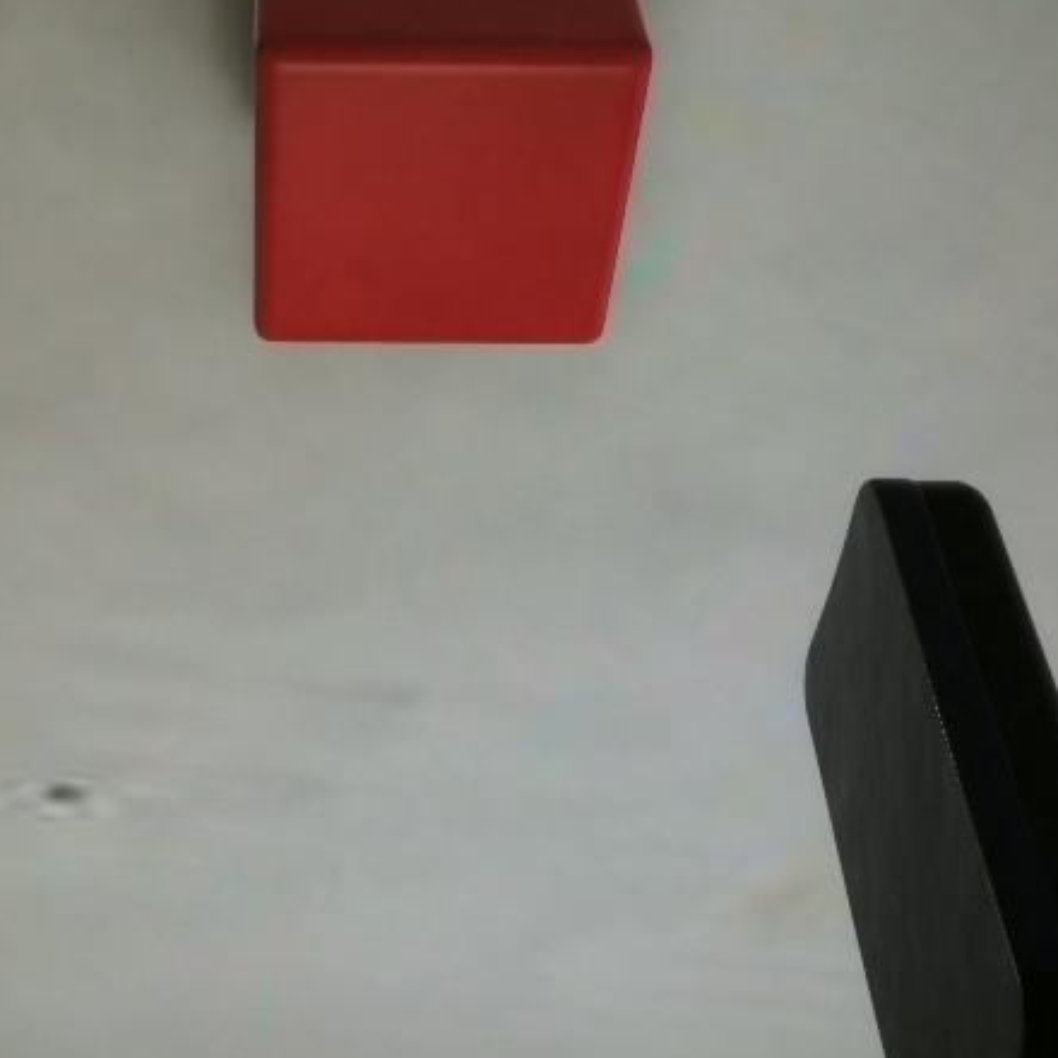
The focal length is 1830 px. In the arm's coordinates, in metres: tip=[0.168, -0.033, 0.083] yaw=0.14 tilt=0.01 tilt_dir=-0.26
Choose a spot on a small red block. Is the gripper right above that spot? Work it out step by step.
Small red block: pixel (373, 174)
Spot straight below the gripper: (345, 234)
Gap right in the picture: about 0.002 m
Gap up in the picture: about 0.006 m
Picture right, in the arm's axes = (cos(yaw), sin(yaw)) = (cos(0.14), sin(0.14)) = (0.990, 0.140)
Picture up, in the arm's axes = (-sin(yaw), cos(yaw)) = (-0.140, 0.990)
Move = gap right * picture right + gap up * picture up = 0.002 * (0.990, 0.140) + 0.006 * (-0.140, 0.990) = (0.001, 0.006) m
New position = tip + move = (0.168, -0.033) + (0.001, 0.006) = (0.169, -0.027) m
Distance to move = sqrt(0.001^2 + 0.006^2) = 0.006 m
Lined up (within 0.02 m)? 0.006 < 0.02, so yes
